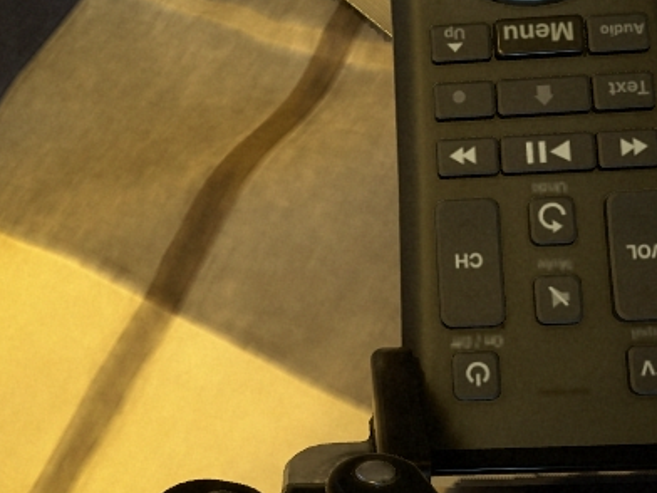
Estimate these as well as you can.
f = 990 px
Tell me the distance from the camera to the surface at (292, 230). Report lengths in meters. Number only.
0.216
Which is closer: the surface at (356, 368), the surface at (542, 126)?
surface at (542, 126)
I'd like to know which is nearer the camera: the surface at (470, 490) or the surface at (617, 249).
surface at (617, 249)
